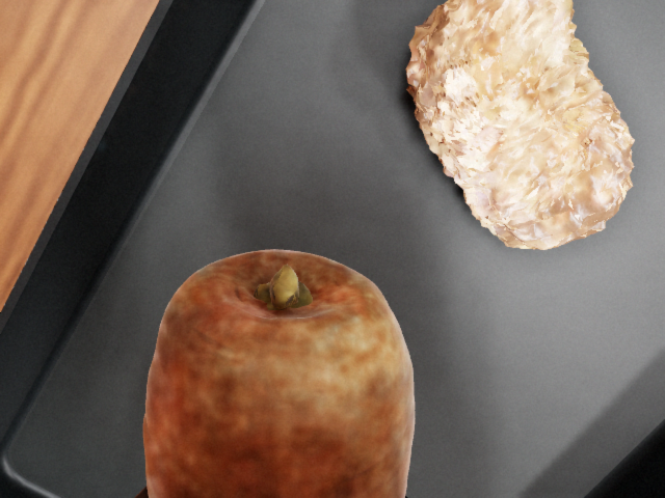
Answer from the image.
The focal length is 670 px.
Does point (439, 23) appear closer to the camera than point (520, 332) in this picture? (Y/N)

Y.

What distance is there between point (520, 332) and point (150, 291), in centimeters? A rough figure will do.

Around 11 centimetres.

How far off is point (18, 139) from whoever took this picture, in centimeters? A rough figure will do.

Around 19 centimetres.

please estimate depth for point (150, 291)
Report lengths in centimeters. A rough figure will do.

Around 20 centimetres.

